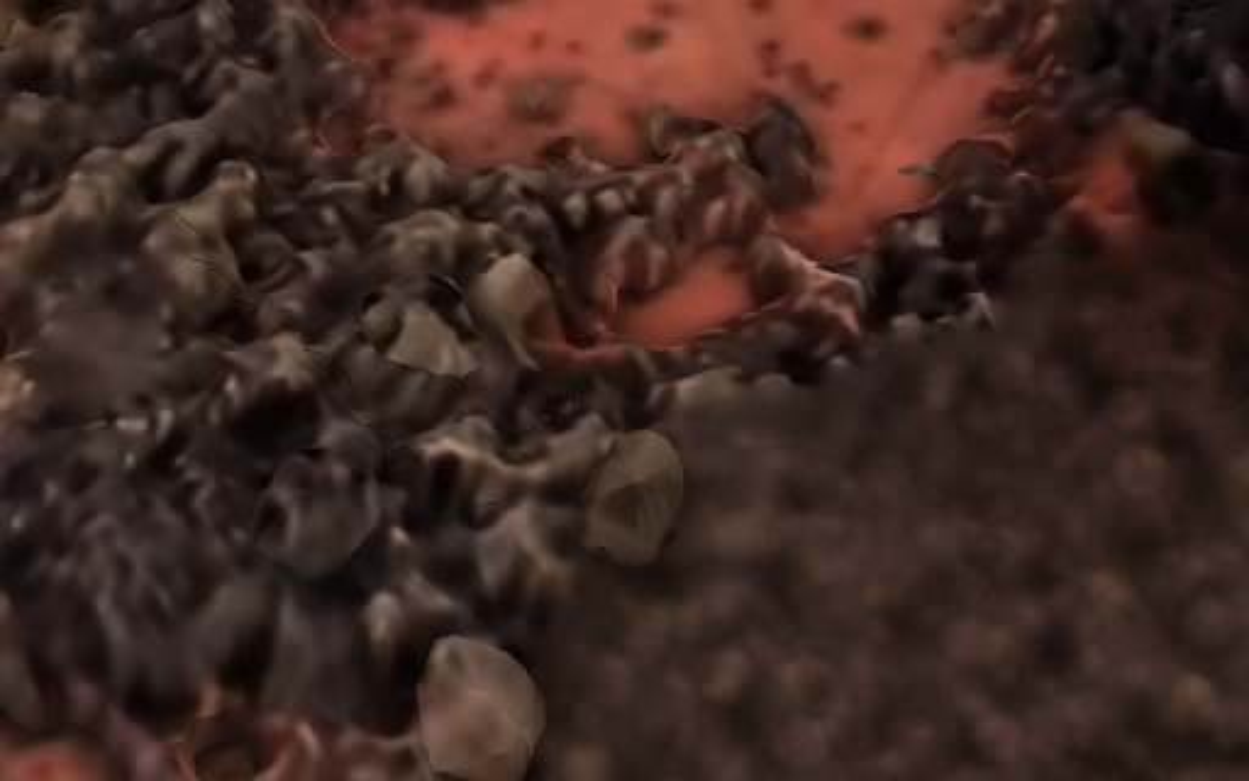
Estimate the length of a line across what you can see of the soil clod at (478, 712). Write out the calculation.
Physical span ~ 1.8 cm
Edge pixels: (420, 695), (541, 732)
Apparent span = sqrt((541 - 420)**2 + (732 - 695)**2) = 127 px
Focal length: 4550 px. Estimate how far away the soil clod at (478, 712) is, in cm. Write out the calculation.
Distance from the camera = focal length * physical span / apparent span = 4550 * 1.8 / 127 = 64.5 cm
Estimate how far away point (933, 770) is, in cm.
63.0
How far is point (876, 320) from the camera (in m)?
0.664
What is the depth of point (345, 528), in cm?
62.9
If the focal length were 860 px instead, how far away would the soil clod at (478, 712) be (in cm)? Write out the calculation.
Distance from the camera = focal length * physical span / apparent span = 860 * 1.8 / 127 = 12.2 cm
